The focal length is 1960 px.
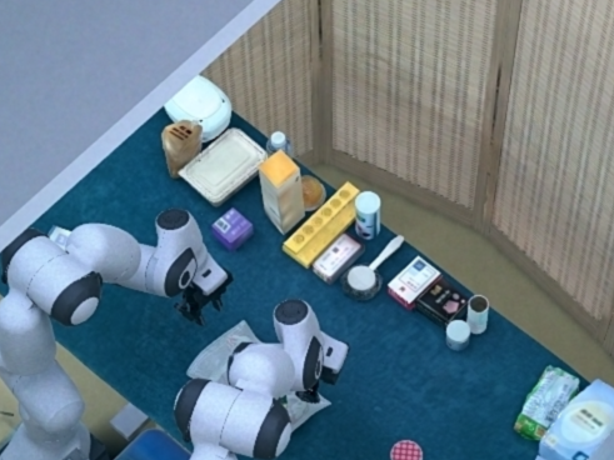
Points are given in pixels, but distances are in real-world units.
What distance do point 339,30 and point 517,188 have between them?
610 mm

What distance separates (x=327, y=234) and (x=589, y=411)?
0.76 m

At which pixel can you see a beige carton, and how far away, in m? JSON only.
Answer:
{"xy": [280, 198], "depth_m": 4.376}

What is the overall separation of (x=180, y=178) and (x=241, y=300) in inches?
14.16

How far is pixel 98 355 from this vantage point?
14.375ft

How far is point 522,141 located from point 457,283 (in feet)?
1.78

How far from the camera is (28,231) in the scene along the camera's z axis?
372.9 cm

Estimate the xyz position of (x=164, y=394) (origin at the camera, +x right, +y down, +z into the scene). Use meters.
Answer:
(-0.315, 0.363, 4.329)

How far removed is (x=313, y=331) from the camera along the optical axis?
395.3 centimetres

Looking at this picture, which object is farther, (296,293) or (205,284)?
(296,293)

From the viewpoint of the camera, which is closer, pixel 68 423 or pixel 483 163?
pixel 68 423

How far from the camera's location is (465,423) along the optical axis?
4.27 metres

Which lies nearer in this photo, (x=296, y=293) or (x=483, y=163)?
(x=296, y=293)

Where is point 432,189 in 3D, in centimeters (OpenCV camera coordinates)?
(33.9, -11.0, 531.4)

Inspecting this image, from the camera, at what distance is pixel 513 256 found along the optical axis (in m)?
5.29

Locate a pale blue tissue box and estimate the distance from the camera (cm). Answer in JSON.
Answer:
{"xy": [609, 425], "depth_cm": 413.8}

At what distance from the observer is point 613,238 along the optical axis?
4.74 meters

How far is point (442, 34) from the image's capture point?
4.69m

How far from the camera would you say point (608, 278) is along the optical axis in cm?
490.0

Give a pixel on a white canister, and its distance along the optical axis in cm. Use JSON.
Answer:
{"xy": [369, 230], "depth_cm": 447.5}
